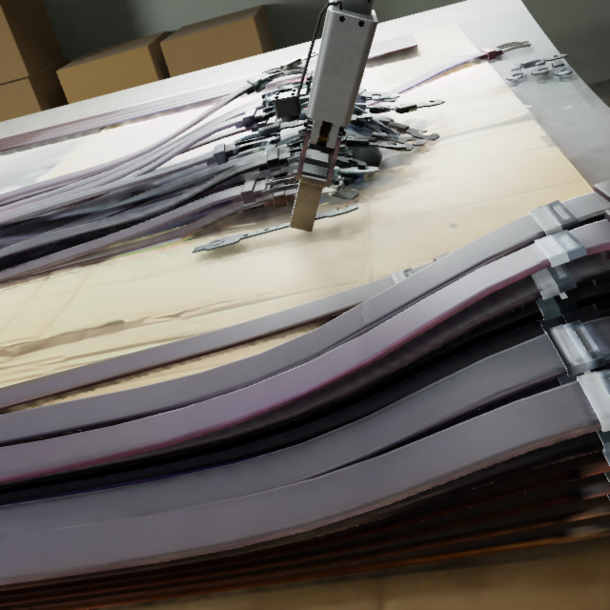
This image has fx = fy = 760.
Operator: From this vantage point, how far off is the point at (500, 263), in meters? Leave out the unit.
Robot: 0.391
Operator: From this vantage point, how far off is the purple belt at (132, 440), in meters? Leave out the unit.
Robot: 0.433
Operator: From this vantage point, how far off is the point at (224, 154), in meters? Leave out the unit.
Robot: 0.868
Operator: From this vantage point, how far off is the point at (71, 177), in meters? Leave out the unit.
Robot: 1.042
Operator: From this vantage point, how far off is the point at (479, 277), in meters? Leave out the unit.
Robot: 0.388
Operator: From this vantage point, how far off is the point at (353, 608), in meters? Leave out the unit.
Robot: 0.344
